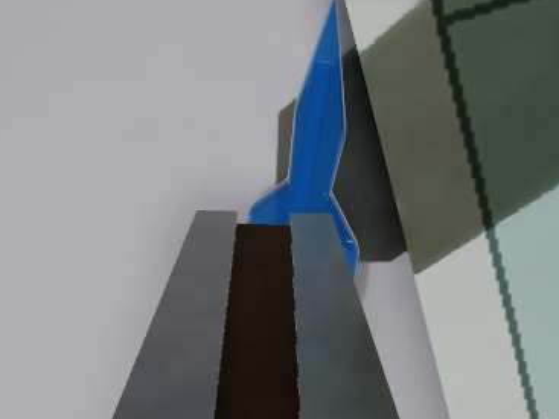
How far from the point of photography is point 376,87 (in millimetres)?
87

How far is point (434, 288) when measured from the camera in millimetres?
94

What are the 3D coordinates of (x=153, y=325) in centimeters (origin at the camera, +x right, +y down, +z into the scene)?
(-0.9, 0.8, 6.1)

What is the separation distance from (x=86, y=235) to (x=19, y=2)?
0.082 feet

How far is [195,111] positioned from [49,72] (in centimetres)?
1.5

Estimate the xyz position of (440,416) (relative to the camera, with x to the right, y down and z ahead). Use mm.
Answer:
(19, 24, 106)

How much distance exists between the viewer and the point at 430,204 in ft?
0.30

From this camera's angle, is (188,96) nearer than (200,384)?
No

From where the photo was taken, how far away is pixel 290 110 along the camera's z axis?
9.4 cm

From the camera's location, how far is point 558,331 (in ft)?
0.31

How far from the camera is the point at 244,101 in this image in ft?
0.31

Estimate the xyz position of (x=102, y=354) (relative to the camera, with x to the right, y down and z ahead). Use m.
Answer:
(-0.020, 0.017, 0.103)

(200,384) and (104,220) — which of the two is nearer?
(200,384)

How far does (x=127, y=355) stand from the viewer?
0.10m

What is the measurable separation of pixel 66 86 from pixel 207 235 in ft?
0.09

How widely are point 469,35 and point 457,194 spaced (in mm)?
15

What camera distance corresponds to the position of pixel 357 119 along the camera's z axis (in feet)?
0.31

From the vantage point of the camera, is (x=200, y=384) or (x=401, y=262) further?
(x=401, y=262)

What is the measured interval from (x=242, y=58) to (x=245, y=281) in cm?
3.1

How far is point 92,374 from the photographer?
10.4cm
